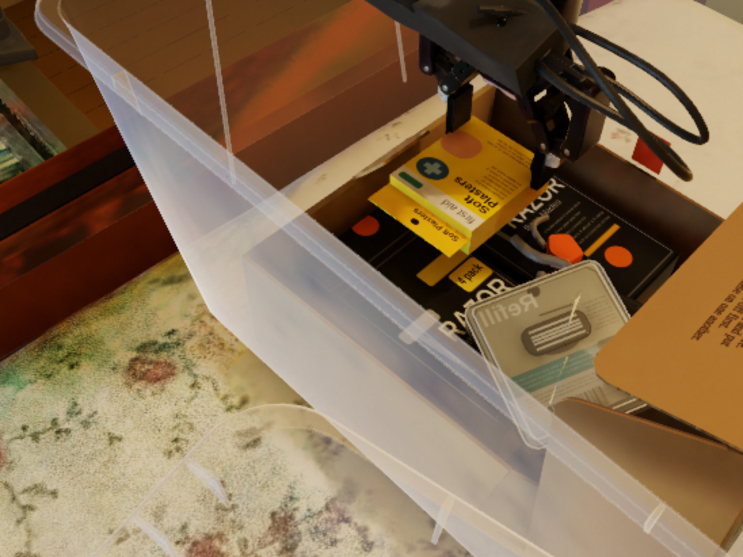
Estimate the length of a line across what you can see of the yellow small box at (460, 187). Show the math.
Real size ≈ 8.1 cm
Opposite edges: (427, 147), (496, 231)
Apparent size = sqrt((496 - 427)^2 + (231 - 147)^2) = 109 px
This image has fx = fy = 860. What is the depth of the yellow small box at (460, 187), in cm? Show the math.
Distance from the camera = focal length * real size / apparent size = 860 * 8.1 / 109 = 63.9 cm
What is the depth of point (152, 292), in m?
0.70
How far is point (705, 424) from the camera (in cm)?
37.4
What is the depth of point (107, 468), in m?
0.60
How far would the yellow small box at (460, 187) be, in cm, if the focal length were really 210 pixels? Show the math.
Distance from the camera = focal length * real size / apparent size = 210 * 8.1 / 109 = 15.6 cm
